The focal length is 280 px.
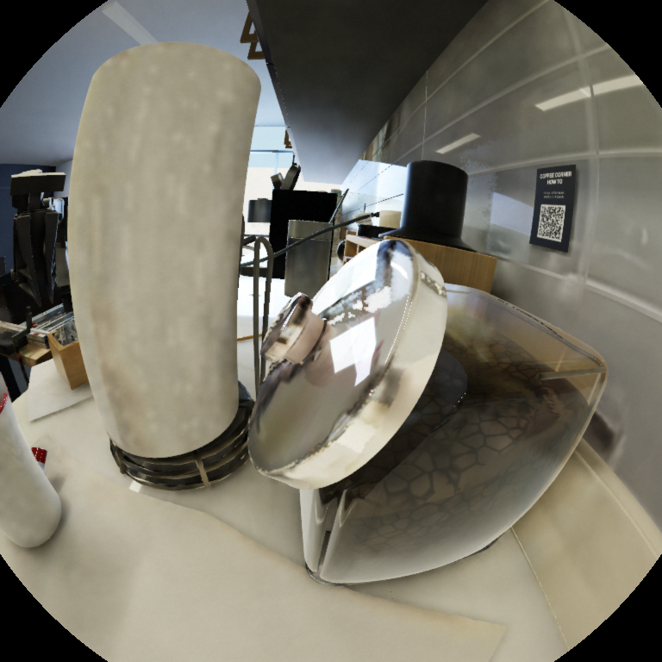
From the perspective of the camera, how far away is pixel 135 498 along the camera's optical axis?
0.154 meters

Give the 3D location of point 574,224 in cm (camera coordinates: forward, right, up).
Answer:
(14.5, 19.2, 8.4)

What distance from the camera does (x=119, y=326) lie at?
0.127 m

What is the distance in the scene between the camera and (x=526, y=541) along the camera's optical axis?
133 mm

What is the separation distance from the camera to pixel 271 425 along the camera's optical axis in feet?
0.377

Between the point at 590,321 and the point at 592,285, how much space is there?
26 millimetres

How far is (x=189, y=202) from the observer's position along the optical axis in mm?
129

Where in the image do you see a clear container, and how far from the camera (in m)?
(512, 373), 0.069 m

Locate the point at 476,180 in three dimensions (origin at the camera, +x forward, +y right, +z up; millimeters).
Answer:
(283, 187, 194)

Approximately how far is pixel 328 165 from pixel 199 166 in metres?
1.611

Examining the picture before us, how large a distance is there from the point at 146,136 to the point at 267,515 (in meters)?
0.262

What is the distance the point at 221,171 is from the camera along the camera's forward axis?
140mm

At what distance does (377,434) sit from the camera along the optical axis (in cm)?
7.7

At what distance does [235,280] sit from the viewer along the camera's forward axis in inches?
7.69

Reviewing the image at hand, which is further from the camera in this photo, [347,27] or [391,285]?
[347,27]

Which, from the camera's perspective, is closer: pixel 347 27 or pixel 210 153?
pixel 210 153

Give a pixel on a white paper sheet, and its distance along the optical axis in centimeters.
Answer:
[46,402], 21.1 centimeters

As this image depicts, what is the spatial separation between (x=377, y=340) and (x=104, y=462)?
274 mm

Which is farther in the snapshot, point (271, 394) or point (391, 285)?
point (271, 394)

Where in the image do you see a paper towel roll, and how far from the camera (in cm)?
(177, 227), 12.9 cm

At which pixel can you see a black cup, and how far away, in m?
(440, 195), 0.220 m
